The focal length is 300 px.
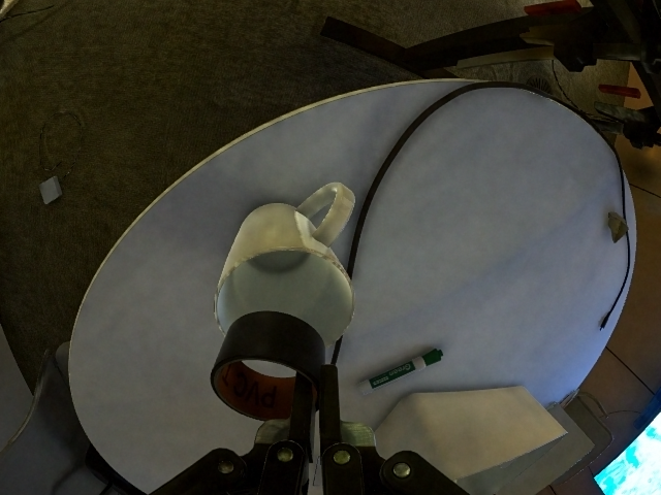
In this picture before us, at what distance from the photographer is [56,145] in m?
0.694

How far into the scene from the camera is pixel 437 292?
0.327 m

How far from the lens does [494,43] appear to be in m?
0.431

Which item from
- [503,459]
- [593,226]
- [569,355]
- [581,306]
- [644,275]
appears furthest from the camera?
[644,275]

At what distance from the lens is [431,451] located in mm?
308

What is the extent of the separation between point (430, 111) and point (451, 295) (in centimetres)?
21.4

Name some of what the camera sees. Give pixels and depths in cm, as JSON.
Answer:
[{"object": "black cable", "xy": [502, 84], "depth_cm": 21.3}, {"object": "small black tape roll", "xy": [257, 399], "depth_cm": 12.8}, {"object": "green whiteboard marker", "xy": [404, 369], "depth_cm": 35.7}, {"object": "white cup", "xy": [285, 268], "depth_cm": 26.5}, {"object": "crumpled paper scrap", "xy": [614, 221], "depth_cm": 35.3}, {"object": "power adapter", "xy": [50, 186], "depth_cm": 71.9}]

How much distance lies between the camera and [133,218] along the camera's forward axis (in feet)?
2.896

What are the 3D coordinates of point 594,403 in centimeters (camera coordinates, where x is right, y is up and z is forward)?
(151.9, -90.1, 107.4)

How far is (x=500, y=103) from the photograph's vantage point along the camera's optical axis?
0.244 m

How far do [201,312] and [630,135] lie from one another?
64.9cm

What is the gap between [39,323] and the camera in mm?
938

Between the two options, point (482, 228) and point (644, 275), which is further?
point (644, 275)

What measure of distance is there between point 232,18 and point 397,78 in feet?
1.859

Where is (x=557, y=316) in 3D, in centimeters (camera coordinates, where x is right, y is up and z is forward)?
(42.0, -12.7, 43.4)

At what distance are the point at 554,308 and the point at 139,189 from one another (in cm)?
115.9

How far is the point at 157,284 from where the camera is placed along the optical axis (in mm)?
251

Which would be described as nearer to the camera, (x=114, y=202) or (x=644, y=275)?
(x=114, y=202)
